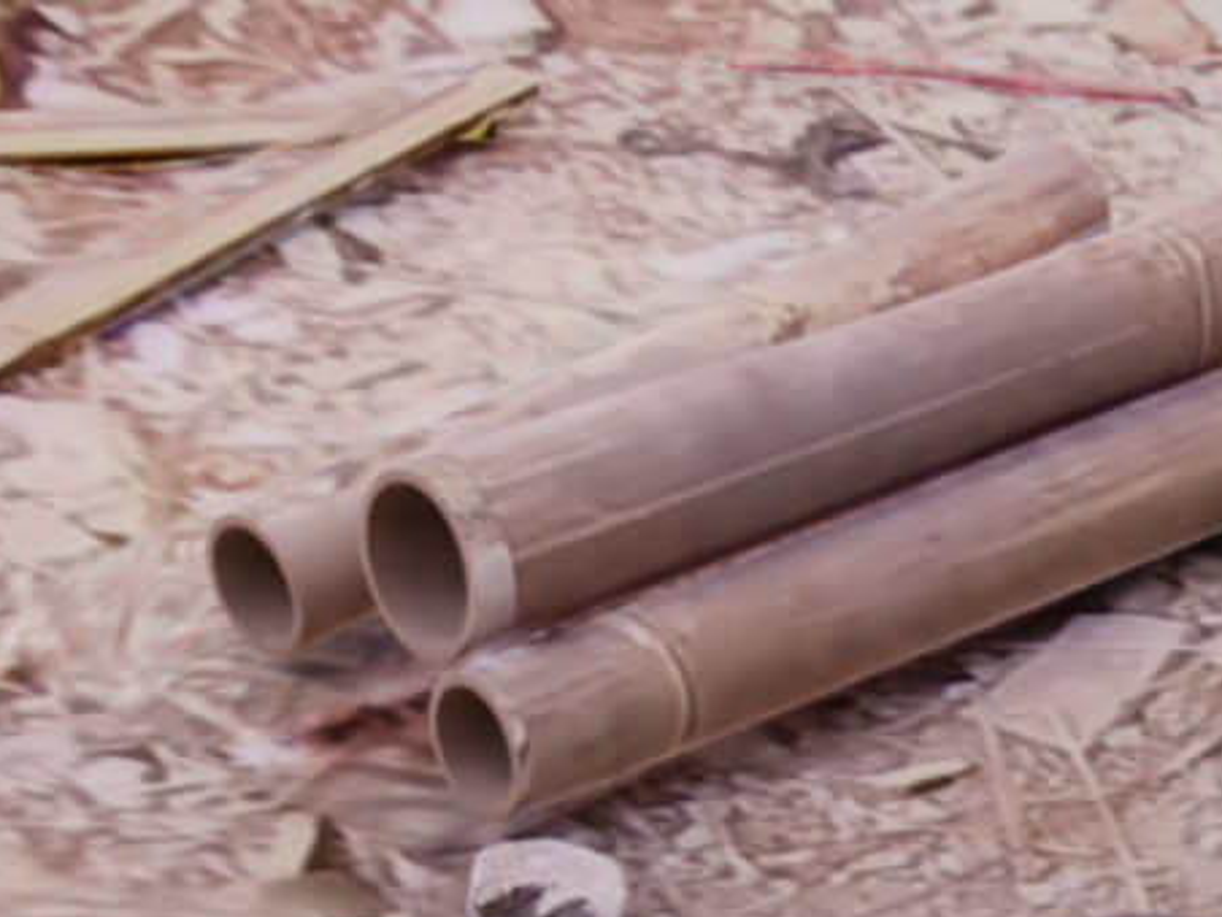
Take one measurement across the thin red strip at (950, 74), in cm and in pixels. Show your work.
Physical size ≈ 24.4 cm
Edge pixels: (727, 56), (1186, 93)
Size in the image = √((1186 − 727)² + (93 − 56)²) = 460 px
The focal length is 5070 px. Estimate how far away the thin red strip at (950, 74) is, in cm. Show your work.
Depth = focal length × physical size / size in the image = 5070 × 24.4 / 460 = 268.9 cm
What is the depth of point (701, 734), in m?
2.13
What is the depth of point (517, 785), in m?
2.07
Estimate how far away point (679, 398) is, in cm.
213.9
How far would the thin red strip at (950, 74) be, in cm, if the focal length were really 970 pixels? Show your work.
Depth = focal length × physical size / size in the image = 970 × 24.4 / 460 = 51.5 cm
